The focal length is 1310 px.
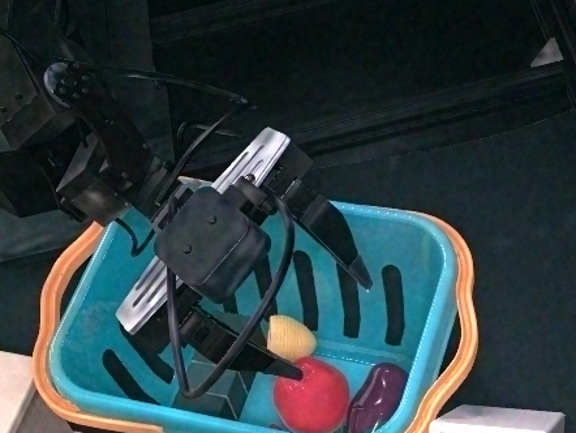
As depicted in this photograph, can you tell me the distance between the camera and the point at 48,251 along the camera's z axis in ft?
3.340

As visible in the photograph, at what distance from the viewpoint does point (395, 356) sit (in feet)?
3.039

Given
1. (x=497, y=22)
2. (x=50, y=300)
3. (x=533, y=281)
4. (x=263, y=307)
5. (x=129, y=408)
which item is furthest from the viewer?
(x=497, y=22)

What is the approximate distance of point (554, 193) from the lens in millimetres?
994

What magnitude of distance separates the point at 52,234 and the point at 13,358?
18.5 cm

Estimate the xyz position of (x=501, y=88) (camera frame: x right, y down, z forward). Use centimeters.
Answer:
(17.0, -10.2, 104.4)

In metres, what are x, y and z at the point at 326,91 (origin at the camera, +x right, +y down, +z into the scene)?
(0.032, -0.105, 1.105)

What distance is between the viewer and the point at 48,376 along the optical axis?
834mm

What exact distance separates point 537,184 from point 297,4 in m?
0.294

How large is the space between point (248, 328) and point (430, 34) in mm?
539

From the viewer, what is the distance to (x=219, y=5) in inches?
45.88

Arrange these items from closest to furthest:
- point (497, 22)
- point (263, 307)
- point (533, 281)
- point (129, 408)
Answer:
point (263, 307)
point (129, 408)
point (533, 281)
point (497, 22)

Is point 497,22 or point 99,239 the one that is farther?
point 497,22

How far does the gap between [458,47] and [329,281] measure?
0.297 m

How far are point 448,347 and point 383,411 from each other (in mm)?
90

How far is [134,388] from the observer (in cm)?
95.9

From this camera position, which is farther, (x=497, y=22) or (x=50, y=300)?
(x=497, y=22)

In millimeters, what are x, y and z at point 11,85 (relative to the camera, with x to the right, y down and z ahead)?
(-151, -71, 724)

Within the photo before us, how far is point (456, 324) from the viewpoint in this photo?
939mm

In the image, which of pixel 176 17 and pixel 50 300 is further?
pixel 176 17

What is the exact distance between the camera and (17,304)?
40.43 inches

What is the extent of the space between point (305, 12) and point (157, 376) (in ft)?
1.284

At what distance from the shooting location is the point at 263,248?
2.251ft
